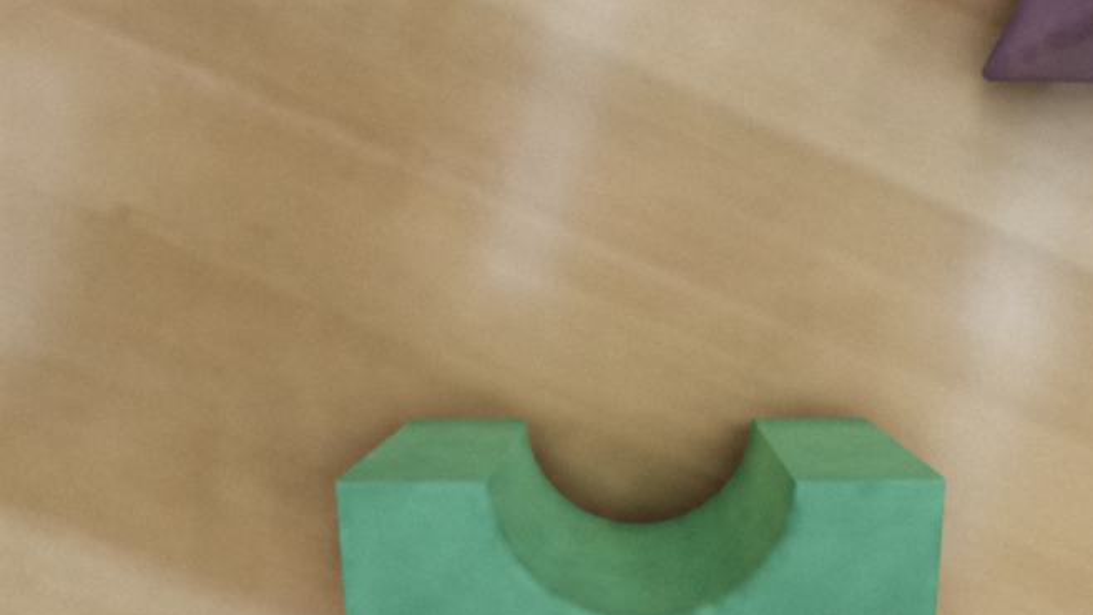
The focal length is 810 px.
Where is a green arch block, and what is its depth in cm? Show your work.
Pixel: (779, 595)
Edges: (342, 586), (938, 583)
Apparent span = √((938 − 342)² + (586 − 583)²) = 596 px
Real span ≈ 7.3 cm
Depth = focal length × real span ÷ apparent span = 810 × 7.3 ÷ 596 = 9.9 cm
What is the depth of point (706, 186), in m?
0.125
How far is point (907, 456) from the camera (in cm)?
10.7
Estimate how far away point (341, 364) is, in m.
0.130
